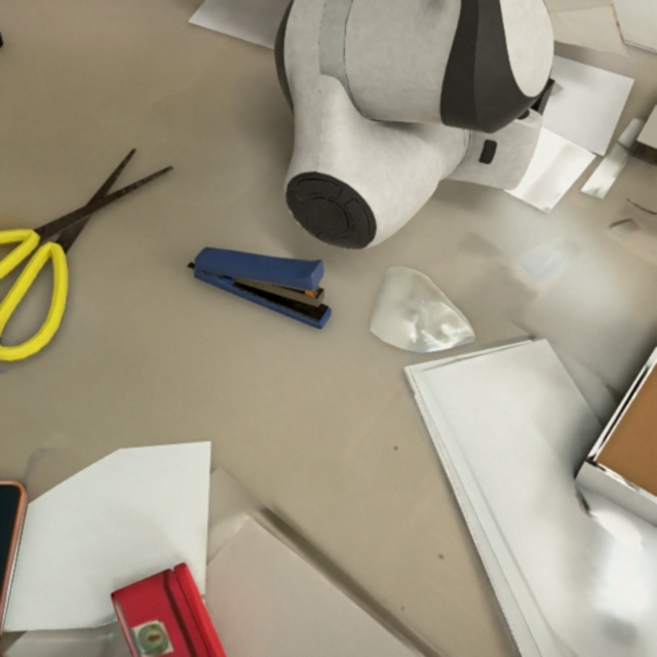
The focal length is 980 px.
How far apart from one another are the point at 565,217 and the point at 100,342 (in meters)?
0.42

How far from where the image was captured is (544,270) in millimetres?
836

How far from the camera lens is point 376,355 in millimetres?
773

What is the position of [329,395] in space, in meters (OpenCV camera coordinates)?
(0.000, 0.051, 0.748)

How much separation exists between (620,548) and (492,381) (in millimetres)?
156

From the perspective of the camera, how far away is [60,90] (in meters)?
0.94

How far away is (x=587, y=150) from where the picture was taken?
0.93 m

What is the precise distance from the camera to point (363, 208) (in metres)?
0.65

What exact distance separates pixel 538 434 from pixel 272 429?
0.20 meters

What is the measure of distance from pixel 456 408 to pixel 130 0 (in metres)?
0.59

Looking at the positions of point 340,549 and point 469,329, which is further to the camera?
point 469,329

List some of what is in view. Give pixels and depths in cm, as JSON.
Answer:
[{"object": "translucent plastic sachet", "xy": [437, 324], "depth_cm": 78.7}, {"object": "blue stapler", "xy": [271, 285], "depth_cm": 77.8}, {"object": "yellow scissors", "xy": [68, 239], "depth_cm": 82.4}, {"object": "white card", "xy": [117, 531], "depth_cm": 66.7}]

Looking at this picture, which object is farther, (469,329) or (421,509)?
(469,329)

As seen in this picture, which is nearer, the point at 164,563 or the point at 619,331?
the point at 164,563

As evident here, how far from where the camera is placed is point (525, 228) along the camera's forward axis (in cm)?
86.5

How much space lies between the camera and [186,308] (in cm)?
79.2

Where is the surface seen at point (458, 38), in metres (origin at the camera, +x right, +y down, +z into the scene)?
(0.076, -0.170, 0.575)

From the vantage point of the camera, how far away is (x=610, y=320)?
31.75 inches
